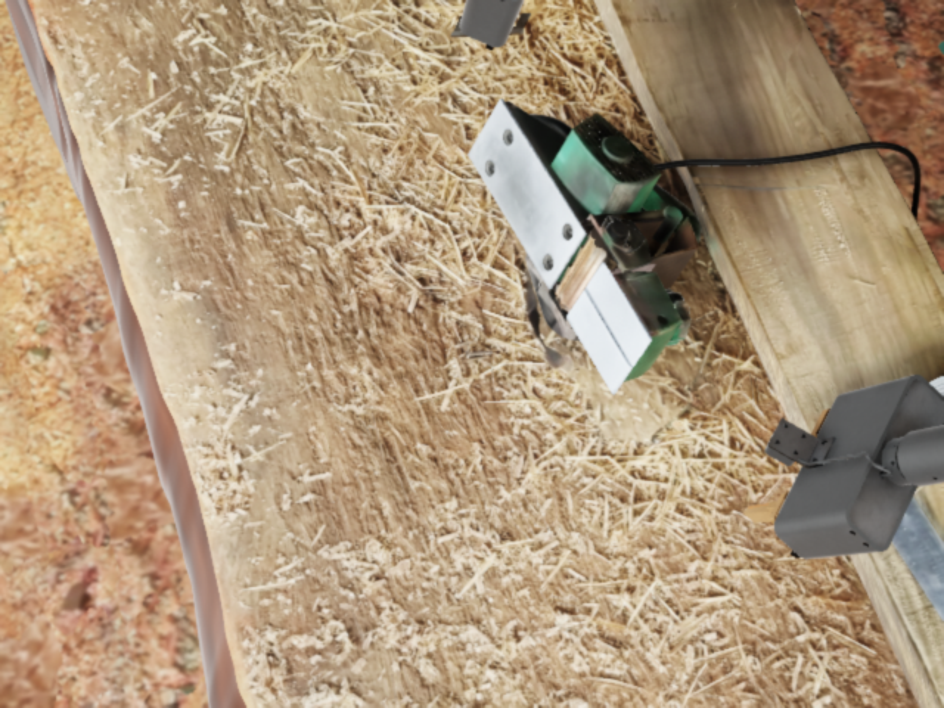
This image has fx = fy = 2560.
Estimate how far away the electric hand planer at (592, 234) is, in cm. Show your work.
Physical size ≈ 28.7 cm
Endpoints: (493, 110), (679, 341)
Apparent size = √((679 - 493)² + (341 - 110)²) = 297 px
Distance = focal length · physical size / apparent size = 2560 · 28.7 / 297 = 247.4 cm
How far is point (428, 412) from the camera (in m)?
2.389
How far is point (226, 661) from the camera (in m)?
2.284
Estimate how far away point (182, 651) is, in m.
3.172
